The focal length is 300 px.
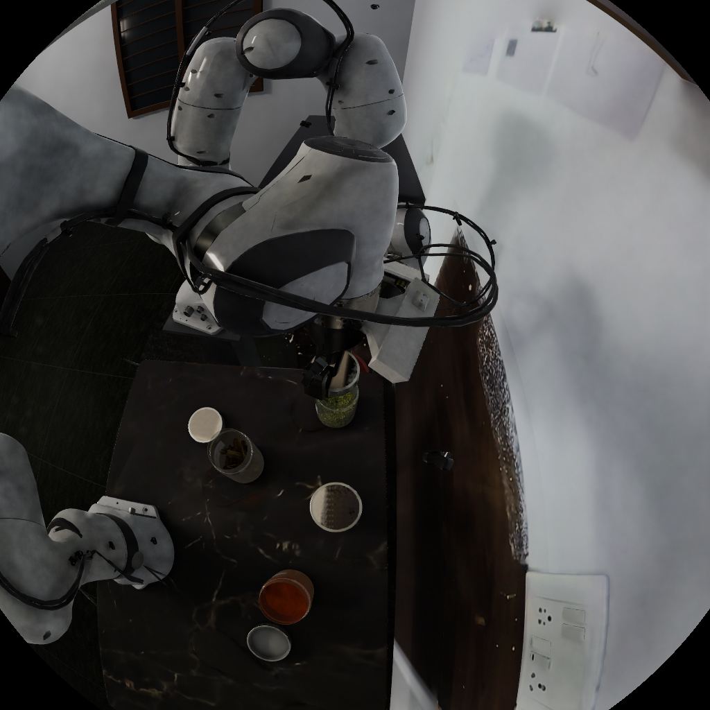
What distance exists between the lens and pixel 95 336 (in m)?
1.414

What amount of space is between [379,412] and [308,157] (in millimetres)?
521

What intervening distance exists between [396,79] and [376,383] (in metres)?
0.573

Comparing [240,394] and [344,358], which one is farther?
[240,394]

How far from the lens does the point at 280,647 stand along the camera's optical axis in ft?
1.120

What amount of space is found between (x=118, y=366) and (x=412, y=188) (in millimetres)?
1738

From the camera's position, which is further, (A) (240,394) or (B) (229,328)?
(A) (240,394)

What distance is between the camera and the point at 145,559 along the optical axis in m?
0.333

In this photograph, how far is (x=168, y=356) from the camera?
140.0 centimetres

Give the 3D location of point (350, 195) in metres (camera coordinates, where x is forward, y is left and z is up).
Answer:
(0.180, 0.003, 0.106)

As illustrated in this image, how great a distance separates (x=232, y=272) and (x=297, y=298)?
1.95 inches

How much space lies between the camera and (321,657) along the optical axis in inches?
13.33

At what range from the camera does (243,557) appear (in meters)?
0.434

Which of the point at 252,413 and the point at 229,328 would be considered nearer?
the point at 229,328

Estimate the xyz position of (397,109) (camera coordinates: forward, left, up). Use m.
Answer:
(0.321, -0.060, 0.344)

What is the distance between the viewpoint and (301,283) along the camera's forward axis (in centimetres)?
18.4

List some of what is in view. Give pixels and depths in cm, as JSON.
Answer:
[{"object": "wall socket", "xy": [558, 618], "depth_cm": 19.4}]

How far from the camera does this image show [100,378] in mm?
1283
